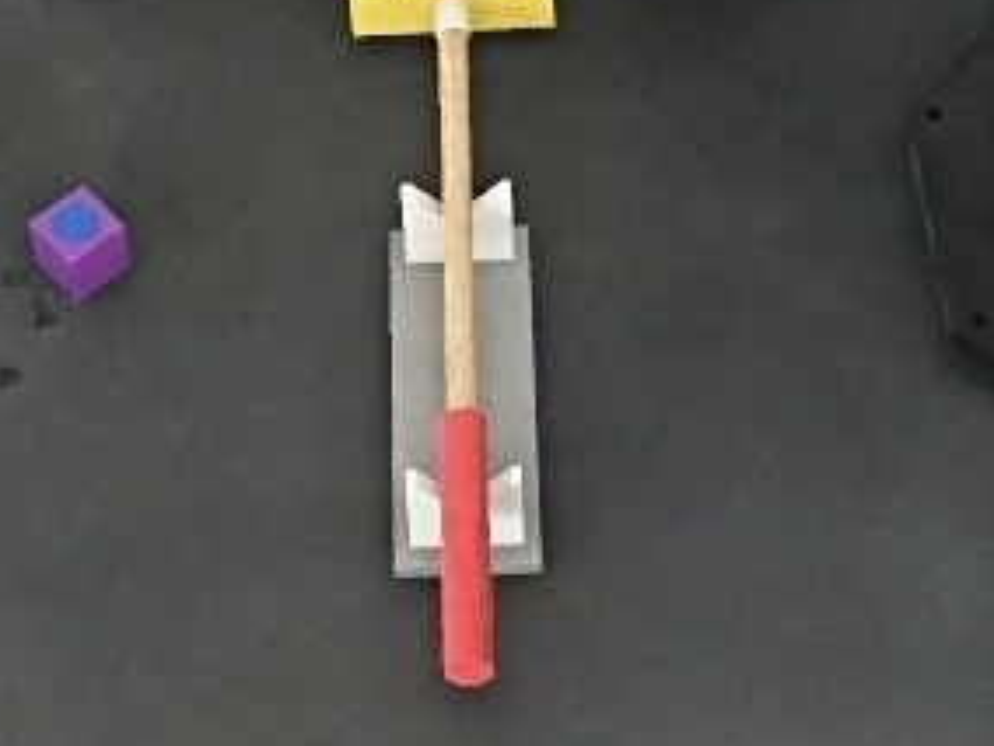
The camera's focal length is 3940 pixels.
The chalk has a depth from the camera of 1.2 metres.
